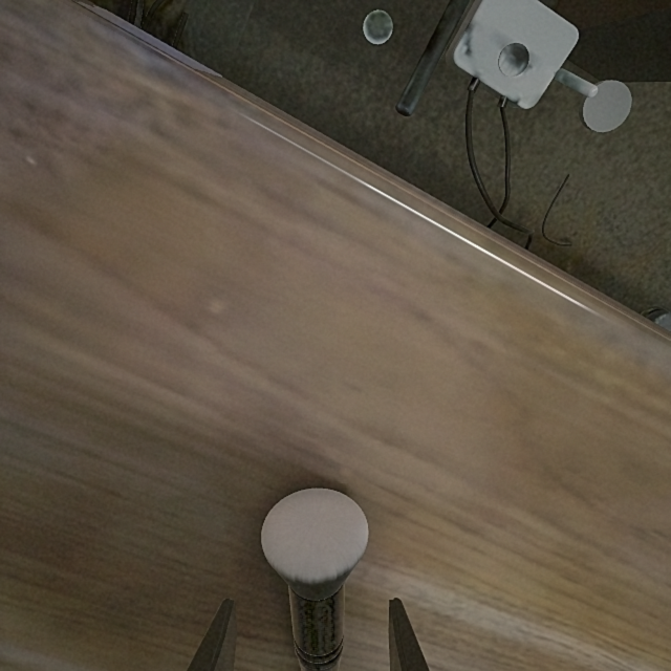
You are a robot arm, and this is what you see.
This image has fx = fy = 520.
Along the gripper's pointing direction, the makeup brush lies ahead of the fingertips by 7 millimeters.
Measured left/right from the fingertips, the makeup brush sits 3 millimeters right.
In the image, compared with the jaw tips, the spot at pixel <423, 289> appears higher.
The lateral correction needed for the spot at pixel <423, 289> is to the right.
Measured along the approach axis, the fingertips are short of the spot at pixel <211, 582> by 40 millimeters.
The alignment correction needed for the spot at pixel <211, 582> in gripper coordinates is 37 millimeters left and 23 millimeters down.
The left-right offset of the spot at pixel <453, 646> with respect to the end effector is 51 millimeters right.
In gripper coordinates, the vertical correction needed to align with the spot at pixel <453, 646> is 57 millimeters down.
